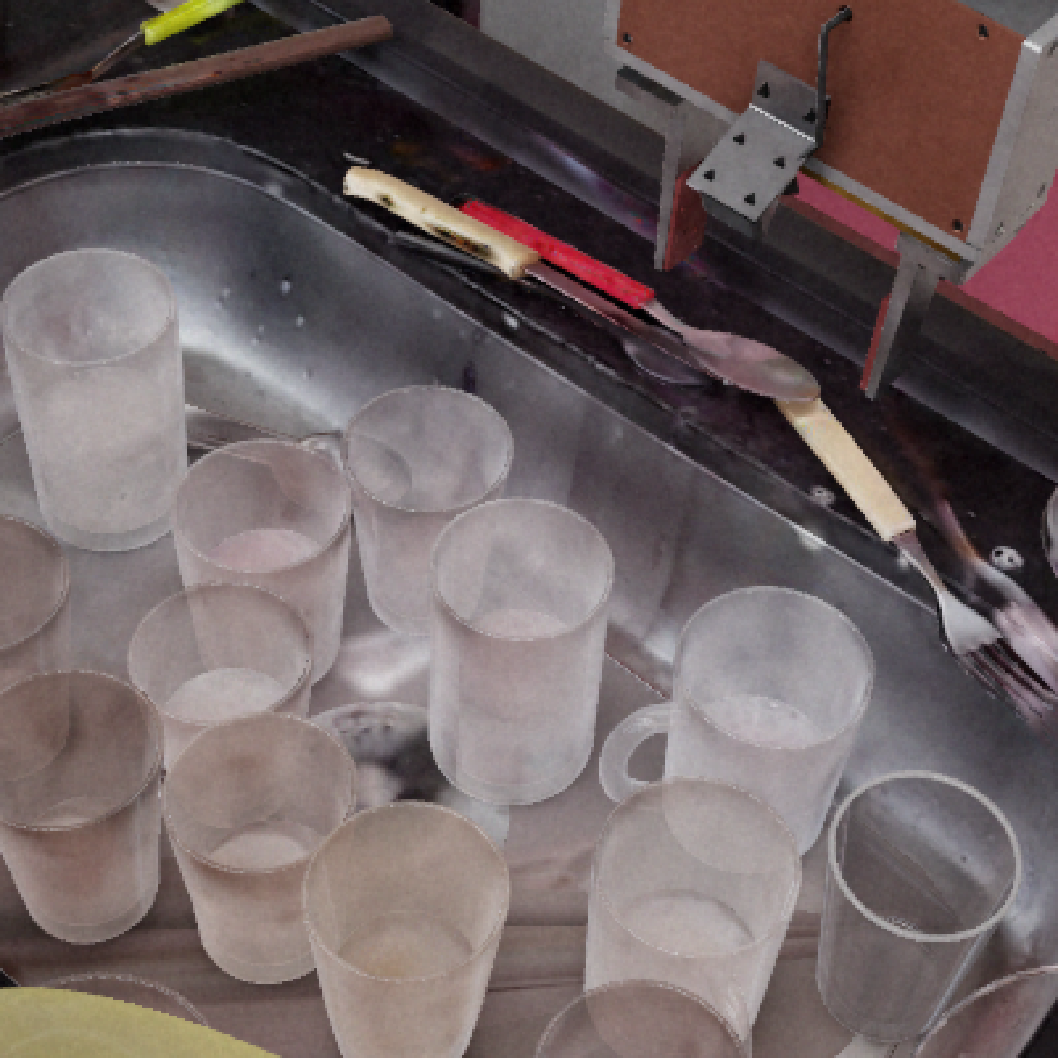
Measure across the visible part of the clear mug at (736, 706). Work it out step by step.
True size ~ 7.3 cm
Endpoints: (672, 682), (849, 750)
Apparent size = sqrt((849 - 672)**2 + (750 - 682)**2) = 190 px
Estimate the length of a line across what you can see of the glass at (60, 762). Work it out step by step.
True size ~ 10.7 cm
Endpoints: (60, 667), (60, 939)
Apparent size = 939 - 667 = 272 px
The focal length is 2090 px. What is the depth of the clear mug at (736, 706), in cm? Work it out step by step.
Depth = focal length * true size / apparent size = 2090 * 7.3 / 190 = 80.3 cm
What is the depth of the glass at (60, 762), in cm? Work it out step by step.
Depth = focal length * true size / apparent size = 2090 * 10.7 / 272 = 82.2 cm
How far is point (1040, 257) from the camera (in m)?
2.28
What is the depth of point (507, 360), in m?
0.91
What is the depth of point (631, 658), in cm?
91.9
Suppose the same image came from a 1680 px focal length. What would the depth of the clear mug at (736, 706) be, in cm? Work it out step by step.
Depth = focal length * true size / apparent size = 1680 * 7.3 / 190 = 64.5 cm
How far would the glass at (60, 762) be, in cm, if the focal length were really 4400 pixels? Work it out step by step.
Depth = focal length * true size / apparent size = 4400 * 10.7 / 272 = 173.1 cm
